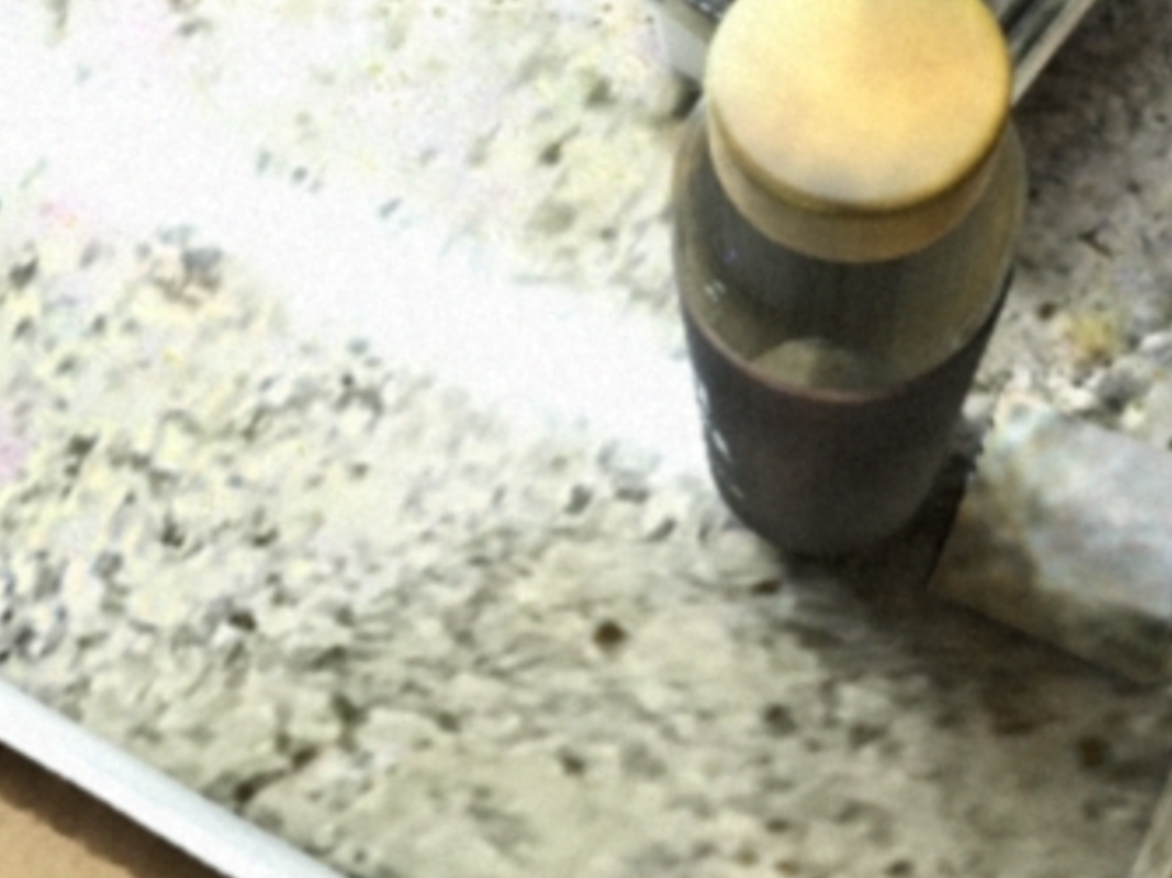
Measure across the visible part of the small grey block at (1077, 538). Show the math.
Real size ~ 6.5 cm
Edges: (1038, 635), (1120, 434)
Apparent size = sqrt((1120 - 1038)**2 + (635 - 434)**2) = 217 px
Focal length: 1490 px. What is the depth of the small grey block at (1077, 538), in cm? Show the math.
Distance from the camera = focal length * real size / apparent size = 1490 * 6.5 / 217 = 44.6 cm
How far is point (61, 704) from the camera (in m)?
0.445
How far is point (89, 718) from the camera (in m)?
0.444
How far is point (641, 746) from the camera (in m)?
0.432
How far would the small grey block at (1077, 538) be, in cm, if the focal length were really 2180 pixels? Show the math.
Distance from the camera = focal length * real size / apparent size = 2180 * 6.5 / 217 = 65.3 cm
